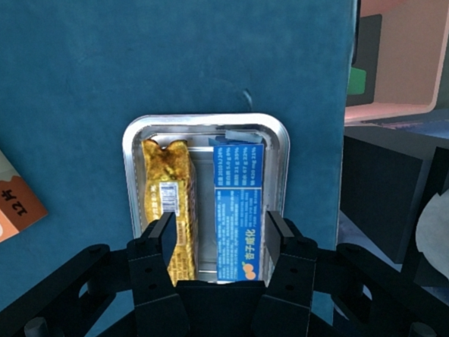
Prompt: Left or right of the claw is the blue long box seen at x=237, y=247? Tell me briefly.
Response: right

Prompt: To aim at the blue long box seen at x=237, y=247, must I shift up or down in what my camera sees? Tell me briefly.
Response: Down, in the camera frame.

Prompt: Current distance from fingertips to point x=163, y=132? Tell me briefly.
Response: Something like 16.6 centimeters.

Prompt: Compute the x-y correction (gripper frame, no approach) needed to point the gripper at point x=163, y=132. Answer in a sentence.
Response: You'd move 6.6 centimeters to the left and 5.0 centimeters up.

